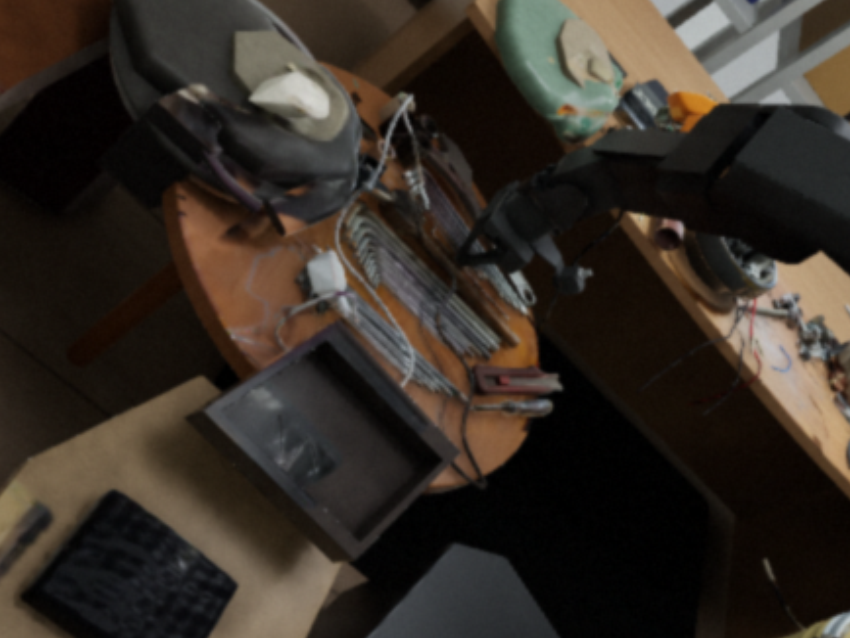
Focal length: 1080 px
Query: Let me know whether the dark open box located at (328, 370) exceeds 90 millimetres in width.
Result: Yes.
Query: How far does the green rounded slab located at (553, 42) sit from the dark open box located at (328, 370)? Measure in millimetres. Digits only.
Result: 515
